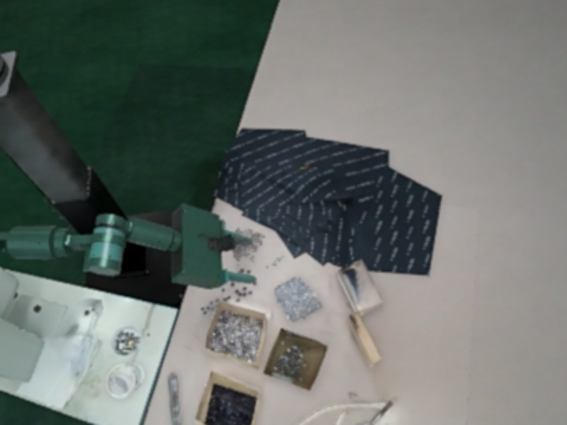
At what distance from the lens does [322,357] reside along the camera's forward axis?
4.020ft

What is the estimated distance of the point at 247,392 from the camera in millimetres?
1210

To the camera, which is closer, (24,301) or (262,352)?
(262,352)

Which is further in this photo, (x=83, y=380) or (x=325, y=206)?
(x=325, y=206)

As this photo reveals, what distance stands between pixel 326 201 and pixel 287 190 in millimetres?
134

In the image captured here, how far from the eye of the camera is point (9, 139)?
1058 mm

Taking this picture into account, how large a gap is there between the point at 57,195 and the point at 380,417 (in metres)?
1.137

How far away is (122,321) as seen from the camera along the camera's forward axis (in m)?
1.344

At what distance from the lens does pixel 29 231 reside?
705 mm

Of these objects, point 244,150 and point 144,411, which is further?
point 244,150

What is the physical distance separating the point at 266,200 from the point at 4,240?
934 millimetres

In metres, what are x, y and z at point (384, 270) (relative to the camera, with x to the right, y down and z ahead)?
(0.291, 0.181, 1.394)

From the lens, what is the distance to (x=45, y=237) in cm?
69.5

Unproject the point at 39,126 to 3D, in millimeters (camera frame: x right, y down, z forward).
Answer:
(-647, -231, 1087)

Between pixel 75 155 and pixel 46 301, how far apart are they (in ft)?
1.690

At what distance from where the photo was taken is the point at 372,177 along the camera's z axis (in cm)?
154.9

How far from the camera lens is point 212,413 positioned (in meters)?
1.173
